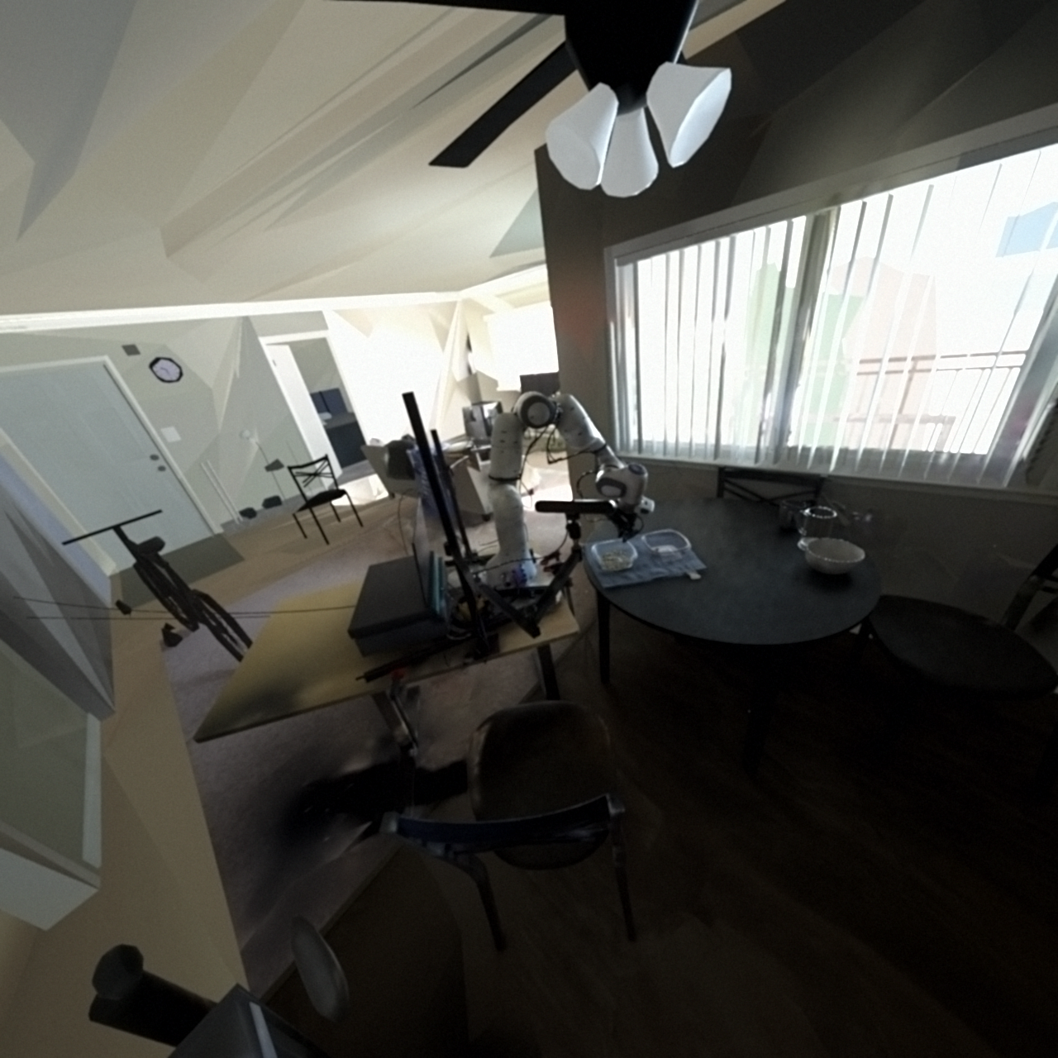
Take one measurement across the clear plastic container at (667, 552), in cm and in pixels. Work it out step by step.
Actual size: about 18.0 cm
Opposite edges: (644, 545), (690, 545)
Size in the image = 690 - 644 = 46 px
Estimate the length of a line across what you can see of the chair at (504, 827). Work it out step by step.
Actual size: about 44.5 cm
Opposite edges: (393, 838), (621, 817)
Size in the image = sqrt((621 - 393)^2 + (838 - 817)^2) = 229 px
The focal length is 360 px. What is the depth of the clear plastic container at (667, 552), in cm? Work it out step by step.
Depth = focal length * actual size / size in the image = 360 * 18.0 / 46 = 140.9 cm
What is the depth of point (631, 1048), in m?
0.940
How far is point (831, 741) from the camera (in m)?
1.494
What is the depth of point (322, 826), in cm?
150.9
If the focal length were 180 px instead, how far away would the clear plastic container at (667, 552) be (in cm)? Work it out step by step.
Depth = focal length * actual size / size in the image = 180 * 18.0 / 46 = 70.4 cm
